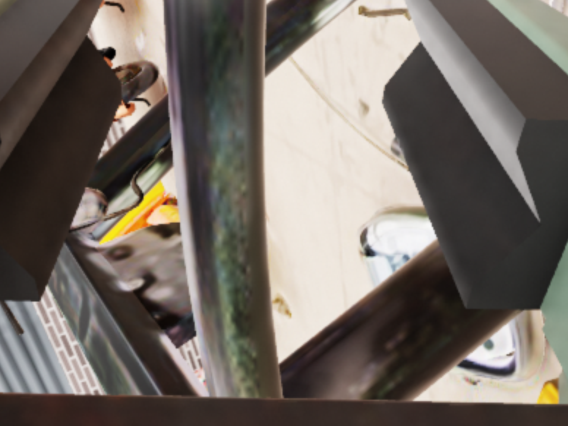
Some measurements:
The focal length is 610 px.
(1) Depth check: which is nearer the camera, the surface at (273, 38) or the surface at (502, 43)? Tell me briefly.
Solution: The surface at (502, 43) is closest.
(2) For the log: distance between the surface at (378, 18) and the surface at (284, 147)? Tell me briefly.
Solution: Around 60 centimetres, point to point.
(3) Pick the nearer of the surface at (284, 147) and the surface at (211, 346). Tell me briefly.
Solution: The surface at (211, 346), it seems.
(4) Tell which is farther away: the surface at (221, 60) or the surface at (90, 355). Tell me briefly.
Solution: The surface at (90, 355) is deeper.
